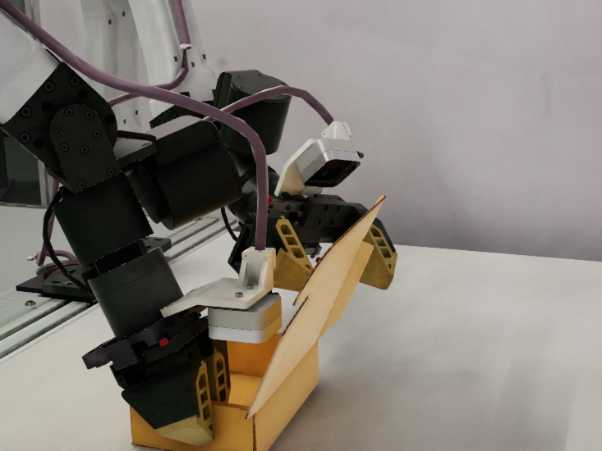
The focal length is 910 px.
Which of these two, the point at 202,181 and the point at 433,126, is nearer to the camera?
the point at 202,181

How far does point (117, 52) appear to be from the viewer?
0.990m

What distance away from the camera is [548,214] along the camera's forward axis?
1231mm

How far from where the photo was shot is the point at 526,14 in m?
1.181

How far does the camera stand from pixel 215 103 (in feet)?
2.802

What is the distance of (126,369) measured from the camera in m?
0.649

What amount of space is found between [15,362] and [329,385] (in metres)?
0.297

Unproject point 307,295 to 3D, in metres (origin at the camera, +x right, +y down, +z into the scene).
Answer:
(0.004, 0.046, 0.599)

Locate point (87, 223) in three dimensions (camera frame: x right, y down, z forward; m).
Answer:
(-0.147, -0.001, 0.623)

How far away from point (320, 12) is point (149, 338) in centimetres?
77.5

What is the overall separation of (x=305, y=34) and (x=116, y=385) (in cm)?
66.6

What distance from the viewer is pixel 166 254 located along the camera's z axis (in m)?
1.202

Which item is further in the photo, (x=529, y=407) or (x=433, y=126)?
(x=433, y=126)

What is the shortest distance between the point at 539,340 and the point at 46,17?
3.071 feet

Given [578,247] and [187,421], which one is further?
[578,247]

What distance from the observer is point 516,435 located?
69.4 centimetres

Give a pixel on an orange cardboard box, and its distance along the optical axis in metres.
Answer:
[254, 375], 0.792 metres

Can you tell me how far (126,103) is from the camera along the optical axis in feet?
3.327
